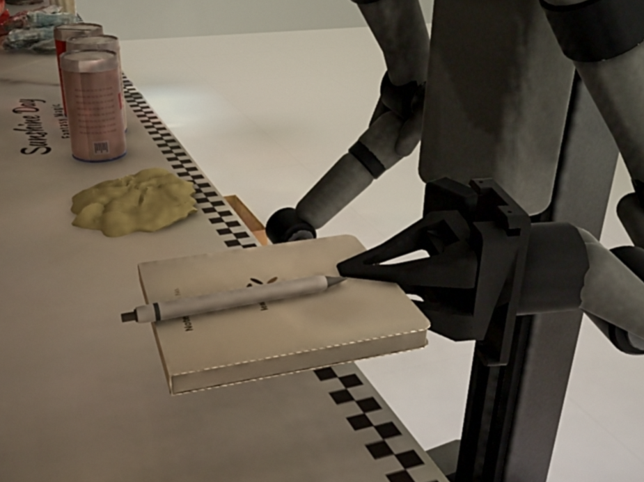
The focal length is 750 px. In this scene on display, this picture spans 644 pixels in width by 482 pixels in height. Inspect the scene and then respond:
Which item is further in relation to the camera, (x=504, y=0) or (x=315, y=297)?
(x=504, y=0)

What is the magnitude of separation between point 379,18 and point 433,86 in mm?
139

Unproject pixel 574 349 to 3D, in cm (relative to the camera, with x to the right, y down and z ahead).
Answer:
(36.8, 15.9, 110.7)

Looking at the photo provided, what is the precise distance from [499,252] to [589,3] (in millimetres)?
304

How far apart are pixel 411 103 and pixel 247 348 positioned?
2.544 ft

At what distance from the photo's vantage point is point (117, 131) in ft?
2.889

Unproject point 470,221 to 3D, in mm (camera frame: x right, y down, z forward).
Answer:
(103, -13, 527)

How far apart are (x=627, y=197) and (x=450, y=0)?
29.7 centimetres

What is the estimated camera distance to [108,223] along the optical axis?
2.340 feet

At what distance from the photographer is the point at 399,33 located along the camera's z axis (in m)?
1.013

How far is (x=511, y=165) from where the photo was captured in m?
0.846

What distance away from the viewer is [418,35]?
1.028 m

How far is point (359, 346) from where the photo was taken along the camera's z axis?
0.388 m

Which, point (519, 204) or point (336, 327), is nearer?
point (336, 327)

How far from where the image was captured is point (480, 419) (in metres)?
1.183

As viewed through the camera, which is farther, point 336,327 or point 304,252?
point 304,252

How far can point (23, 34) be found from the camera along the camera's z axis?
4.586 ft
